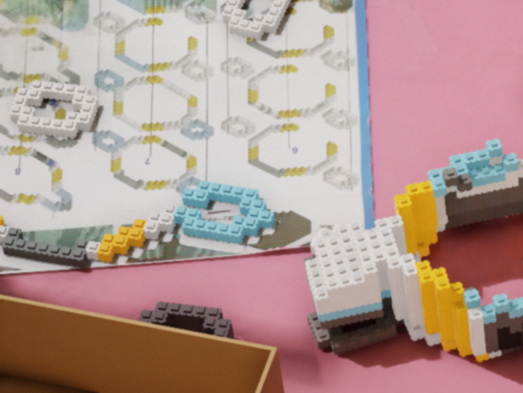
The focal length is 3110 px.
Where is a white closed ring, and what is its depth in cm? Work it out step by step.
Pixel: (29, 122)
Opposite edges: (12, 104), (95, 114)
Apparent size = √((95 − 12)² + (114 − 104)²) = 84 px
Actual size ≈ 4.1 cm
Distance = focal length × actual size / apparent size = 3110 × 4.1 / 84 = 151.8 cm
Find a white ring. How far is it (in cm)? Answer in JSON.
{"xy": [232, 11], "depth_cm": 153.5}
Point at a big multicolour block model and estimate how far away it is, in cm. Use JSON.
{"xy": [395, 274], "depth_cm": 137.6}
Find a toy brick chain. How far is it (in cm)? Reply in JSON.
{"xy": [17, 242], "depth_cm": 144.2}
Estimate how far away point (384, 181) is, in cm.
146.7
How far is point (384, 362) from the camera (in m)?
1.396
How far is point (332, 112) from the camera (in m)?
1.495
